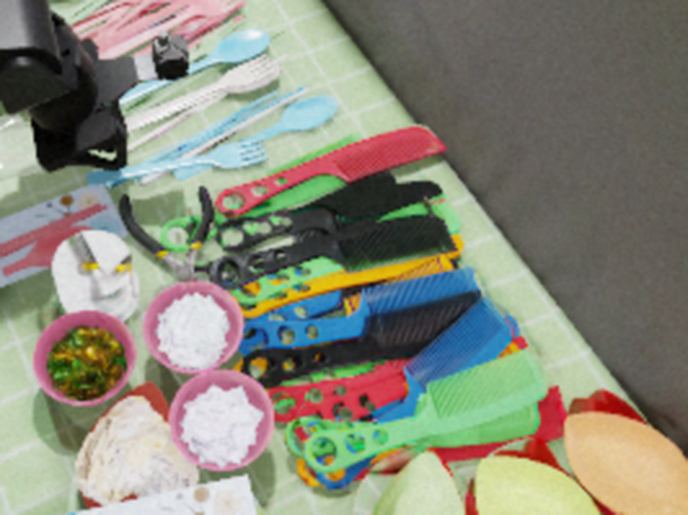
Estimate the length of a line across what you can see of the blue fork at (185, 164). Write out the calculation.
True size ≈ 15.9 cm
Opposite edges: (88, 182), (265, 150)
Size in the image = √((265 − 88)² + (182 − 150)²) = 180 px
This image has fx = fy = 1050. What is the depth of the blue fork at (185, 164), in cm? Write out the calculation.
Depth = focal length × true size / size in the image = 1050 × 15.9 / 180 = 92.8 cm
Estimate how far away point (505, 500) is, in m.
0.764
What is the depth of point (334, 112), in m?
0.974
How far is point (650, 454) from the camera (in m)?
0.782
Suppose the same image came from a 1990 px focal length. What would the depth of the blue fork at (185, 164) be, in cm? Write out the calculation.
Depth = focal length × true size / size in the image = 1990 × 15.9 / 180 = 175.8 cm
